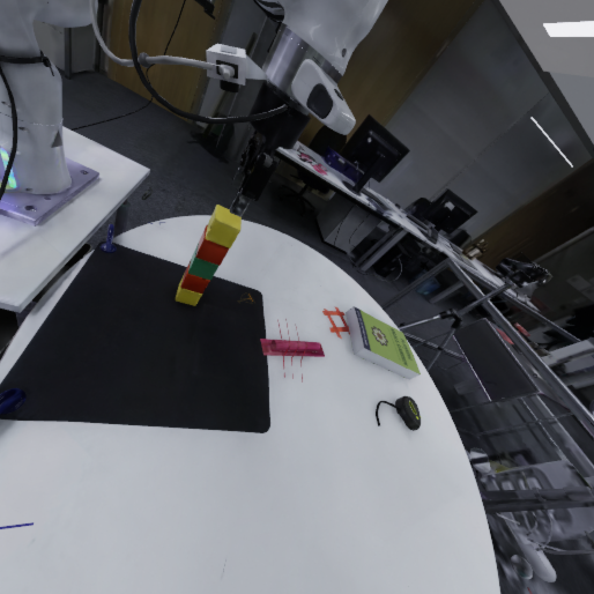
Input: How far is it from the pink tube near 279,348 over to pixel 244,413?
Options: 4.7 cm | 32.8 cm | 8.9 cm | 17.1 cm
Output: 17.1 cm
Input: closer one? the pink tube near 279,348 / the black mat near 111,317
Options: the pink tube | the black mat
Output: the black mat
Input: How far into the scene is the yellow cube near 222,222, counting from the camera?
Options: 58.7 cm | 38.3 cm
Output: 38.3 cm
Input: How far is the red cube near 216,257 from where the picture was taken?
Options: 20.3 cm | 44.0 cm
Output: 44.0 cm
